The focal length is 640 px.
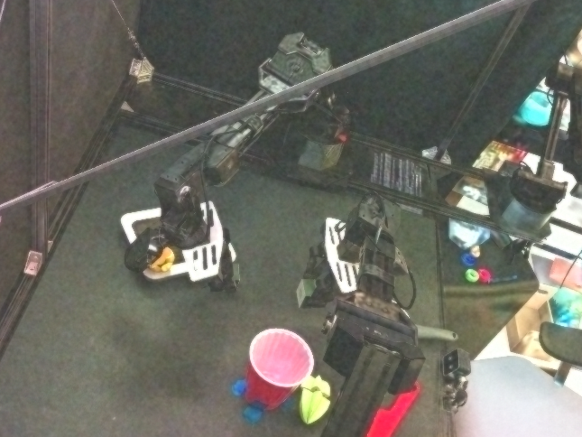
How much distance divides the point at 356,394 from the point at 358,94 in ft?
3.449

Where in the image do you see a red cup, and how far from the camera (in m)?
(270, 368), 1.051 m

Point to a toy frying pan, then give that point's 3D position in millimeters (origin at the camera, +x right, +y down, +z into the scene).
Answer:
[423,333], at (244, 212, 1181)

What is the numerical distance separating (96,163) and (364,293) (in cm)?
73.7

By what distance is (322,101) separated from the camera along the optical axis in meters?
1.285

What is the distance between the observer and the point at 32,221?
0.995 meters

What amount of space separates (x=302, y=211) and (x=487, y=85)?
52.8 cm

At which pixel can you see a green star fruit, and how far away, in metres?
(314,410), 1.006 metres

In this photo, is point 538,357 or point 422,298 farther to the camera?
point 538,357

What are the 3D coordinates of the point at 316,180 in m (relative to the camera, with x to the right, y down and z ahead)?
(0.054, -0.083, 1.382)

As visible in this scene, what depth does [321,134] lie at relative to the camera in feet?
4.498

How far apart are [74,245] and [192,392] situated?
0.345m

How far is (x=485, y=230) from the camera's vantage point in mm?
1709

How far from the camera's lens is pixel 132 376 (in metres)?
0.997

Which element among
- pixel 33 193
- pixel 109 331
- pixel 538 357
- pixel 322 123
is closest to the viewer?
pixel 33 193

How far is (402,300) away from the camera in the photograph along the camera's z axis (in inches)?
49.69

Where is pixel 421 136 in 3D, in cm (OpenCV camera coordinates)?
(32.6, -20.3, 159.7)

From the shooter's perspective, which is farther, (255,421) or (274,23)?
(274,23)

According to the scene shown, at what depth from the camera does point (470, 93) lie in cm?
144.0

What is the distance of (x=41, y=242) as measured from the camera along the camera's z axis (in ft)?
3.373
